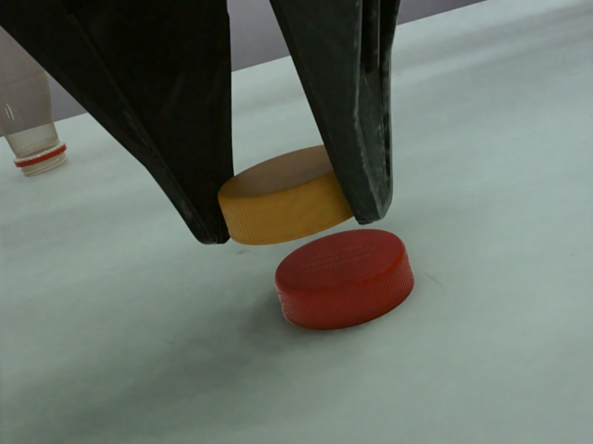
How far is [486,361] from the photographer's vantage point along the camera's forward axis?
151 millimetres

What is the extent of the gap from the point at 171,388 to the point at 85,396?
0.089 feet

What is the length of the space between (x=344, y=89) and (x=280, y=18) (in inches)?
0.73

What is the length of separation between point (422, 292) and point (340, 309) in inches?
0.98

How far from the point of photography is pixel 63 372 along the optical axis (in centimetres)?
20.3

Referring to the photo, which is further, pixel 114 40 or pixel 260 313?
pixel 260 313

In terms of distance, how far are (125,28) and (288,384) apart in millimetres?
93

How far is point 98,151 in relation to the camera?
0.53 metres

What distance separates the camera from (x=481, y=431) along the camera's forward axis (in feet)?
0.43

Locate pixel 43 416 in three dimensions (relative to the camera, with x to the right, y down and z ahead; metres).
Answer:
(-0.069, 0.053, 0.183)

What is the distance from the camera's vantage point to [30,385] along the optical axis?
20.1 cm

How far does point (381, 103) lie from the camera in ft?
0.53

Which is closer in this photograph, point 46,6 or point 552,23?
point 46,6

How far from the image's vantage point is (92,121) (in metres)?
0.70

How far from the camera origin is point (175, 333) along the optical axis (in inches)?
8.12

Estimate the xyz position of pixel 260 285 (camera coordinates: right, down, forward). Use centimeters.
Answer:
(-1.2, 2.1, 22.1)
